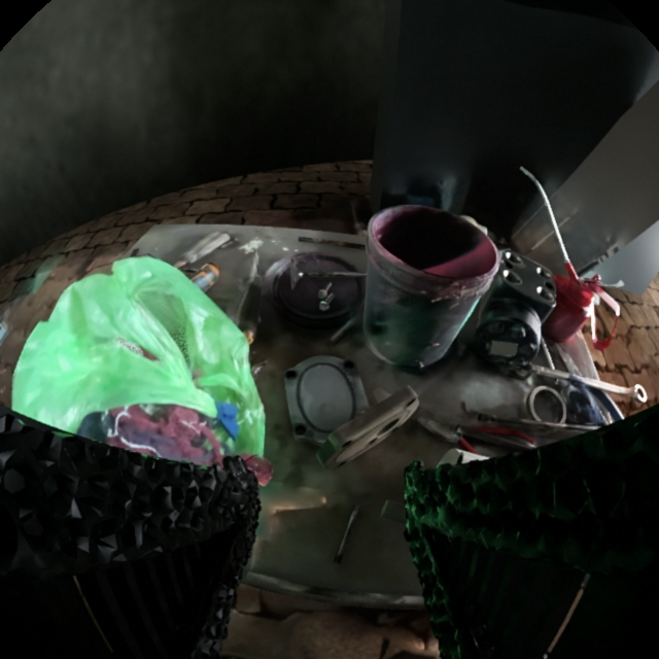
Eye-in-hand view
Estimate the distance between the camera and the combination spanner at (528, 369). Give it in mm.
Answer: Approx. 320 millimeters
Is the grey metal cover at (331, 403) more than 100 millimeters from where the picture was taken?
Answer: Yes
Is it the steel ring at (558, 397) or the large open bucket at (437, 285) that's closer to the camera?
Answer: The large open bucket
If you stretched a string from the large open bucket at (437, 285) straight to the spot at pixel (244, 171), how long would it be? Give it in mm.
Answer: Approx. 1646 millimeters
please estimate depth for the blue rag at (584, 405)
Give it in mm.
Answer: Approx. 270 millimeters
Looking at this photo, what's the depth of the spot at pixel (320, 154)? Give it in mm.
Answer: Approx. 1586 millimeters
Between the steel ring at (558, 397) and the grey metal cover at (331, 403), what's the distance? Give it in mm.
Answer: Approx. 289 millimeters
